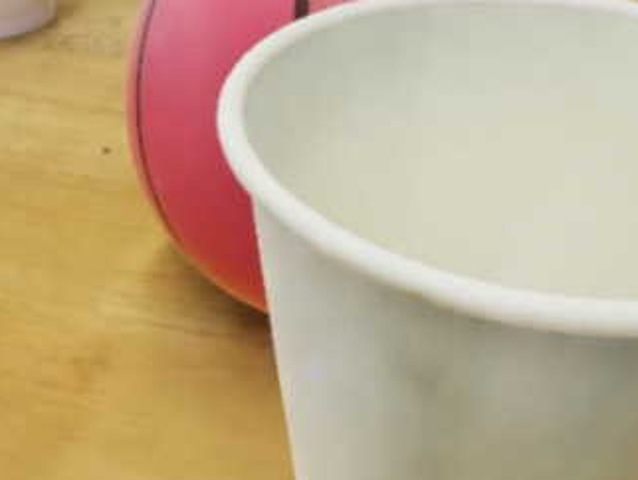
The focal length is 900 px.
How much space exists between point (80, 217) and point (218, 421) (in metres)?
0.103

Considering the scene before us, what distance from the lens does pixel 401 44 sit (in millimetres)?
157

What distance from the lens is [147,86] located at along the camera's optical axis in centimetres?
19.7

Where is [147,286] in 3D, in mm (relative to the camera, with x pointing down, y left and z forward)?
(14, 50, 260)

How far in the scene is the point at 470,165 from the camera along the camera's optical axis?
0.564ft

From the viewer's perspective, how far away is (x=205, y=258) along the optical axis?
21.0 cm

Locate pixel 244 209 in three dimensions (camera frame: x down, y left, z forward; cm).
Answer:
(-0.6, 1.6, 18.8)

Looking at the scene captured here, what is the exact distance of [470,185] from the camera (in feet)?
0.570

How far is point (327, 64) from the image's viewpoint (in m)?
0.150

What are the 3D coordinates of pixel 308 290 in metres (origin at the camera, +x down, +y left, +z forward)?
(0.006, 0.001, 0.111)

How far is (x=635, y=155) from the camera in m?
0.160

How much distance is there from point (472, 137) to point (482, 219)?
17mm

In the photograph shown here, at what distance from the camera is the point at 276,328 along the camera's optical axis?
0.131m

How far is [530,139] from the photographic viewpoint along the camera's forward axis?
168mm
